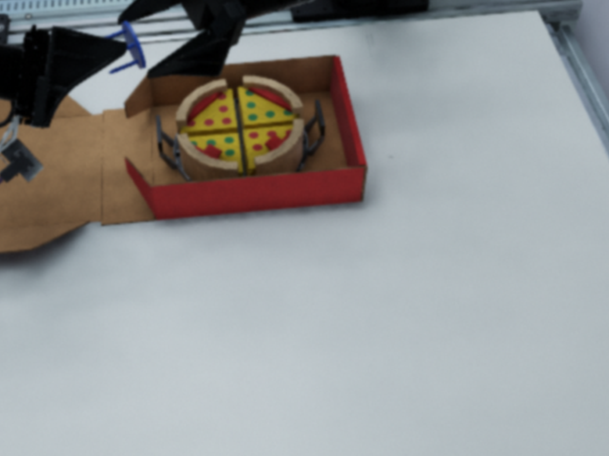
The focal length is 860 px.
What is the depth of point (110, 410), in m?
0.865
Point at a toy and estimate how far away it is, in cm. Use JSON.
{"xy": [287, 161], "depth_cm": 102.0}
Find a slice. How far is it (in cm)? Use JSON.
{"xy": [194, 114], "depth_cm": 106.3}
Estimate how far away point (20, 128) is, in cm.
112.2
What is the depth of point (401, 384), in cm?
87.1
